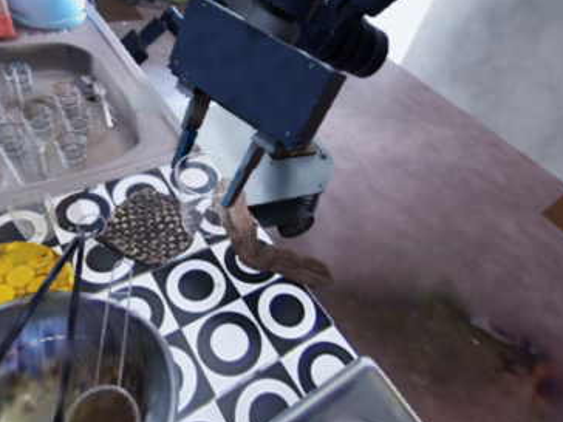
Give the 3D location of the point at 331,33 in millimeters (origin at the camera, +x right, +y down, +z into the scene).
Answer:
(79, -294, 611)

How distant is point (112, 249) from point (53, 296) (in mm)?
147

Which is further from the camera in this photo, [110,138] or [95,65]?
[95,65]

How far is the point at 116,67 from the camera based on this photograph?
0.856 metres

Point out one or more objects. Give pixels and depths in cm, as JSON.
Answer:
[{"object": "bent brown roll", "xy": [283, 263], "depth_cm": 57.0}, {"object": "clear cup", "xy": [204, 175], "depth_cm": 44.4}]

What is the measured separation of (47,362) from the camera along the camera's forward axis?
42.5 cm

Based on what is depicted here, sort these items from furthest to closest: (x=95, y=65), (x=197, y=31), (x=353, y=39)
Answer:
(x=95, y=65) → (x=353, y=39) → (x=197, y=31)

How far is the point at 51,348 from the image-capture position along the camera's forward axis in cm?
42.8

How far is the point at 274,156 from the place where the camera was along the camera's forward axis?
1351mm

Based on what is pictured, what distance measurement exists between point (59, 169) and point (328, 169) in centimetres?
92.3

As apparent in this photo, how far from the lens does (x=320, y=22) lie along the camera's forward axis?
0.631 metres

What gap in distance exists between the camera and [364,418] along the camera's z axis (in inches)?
15.10

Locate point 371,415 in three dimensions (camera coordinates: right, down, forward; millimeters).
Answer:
(90, 206, 387)

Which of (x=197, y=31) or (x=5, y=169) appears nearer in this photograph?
(x=197, y=31)

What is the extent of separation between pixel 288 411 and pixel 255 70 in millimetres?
324

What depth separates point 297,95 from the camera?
316mm

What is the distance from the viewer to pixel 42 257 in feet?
1.676

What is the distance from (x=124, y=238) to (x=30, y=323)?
0.183 m
